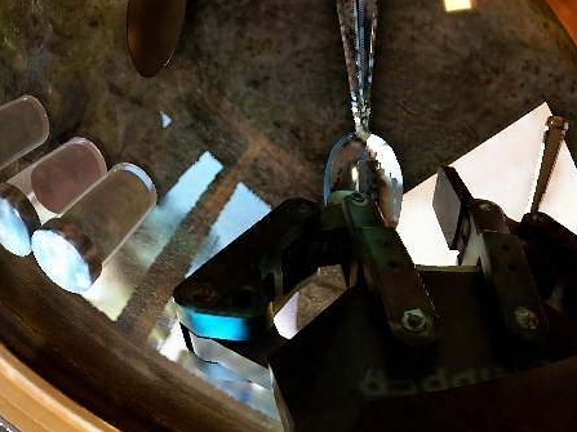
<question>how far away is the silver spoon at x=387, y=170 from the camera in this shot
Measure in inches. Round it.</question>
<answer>Looks like 8 inches.</answer>
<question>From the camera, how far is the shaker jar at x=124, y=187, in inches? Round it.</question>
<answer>Somewhere near 9 inches.</answer>
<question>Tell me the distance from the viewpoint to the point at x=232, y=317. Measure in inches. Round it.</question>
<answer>The point at x=232, y=317 sits about 3 inches away.</answer>
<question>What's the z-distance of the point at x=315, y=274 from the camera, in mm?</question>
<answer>Close to 126 millimeters.</answer>
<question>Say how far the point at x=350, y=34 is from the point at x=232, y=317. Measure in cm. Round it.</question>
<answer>Best guess: 15 centimeters.</answer>
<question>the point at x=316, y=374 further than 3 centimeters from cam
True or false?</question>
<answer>True</answer>
